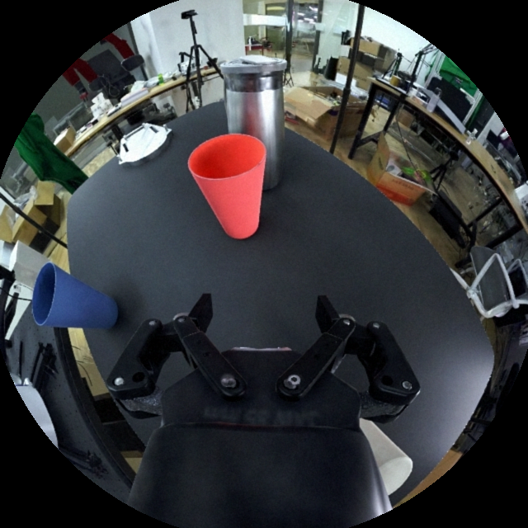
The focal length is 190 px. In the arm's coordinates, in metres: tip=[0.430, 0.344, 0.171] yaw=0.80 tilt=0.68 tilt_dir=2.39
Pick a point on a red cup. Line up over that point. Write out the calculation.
Red cup: pixel (238, 186)
Going straight down, the gripper lands at: (265, 312)
Error right in the picture ≈ -0.026 m
Error up in the picture ≈ 0.107 m
Picture right, in the arm's axes = (cos(yaw), sin(yaw)) = (cos(0.80), sin(0.80)) = (0.697, 0.717)
Picture up, in the arm's axes = (-sin(yaw), cos(yaw)) = (-0.717, 0.697)
Move = error right × picture right + error up × picture up = -0.026 × (0.697, 0.717) + 0.107 × (-0.717, 0.697) = (-0.095, 0.056) m
Target = tip + move = (0.430, 0.344) + (-0.095, 0.056) = (0.335, 0.400) m
Distance to move = √((-0.095)² + 0.056²) = 0.110 m
Lined up before the move (within 0.02 m)? 0.110 ≥ 0.02, so no
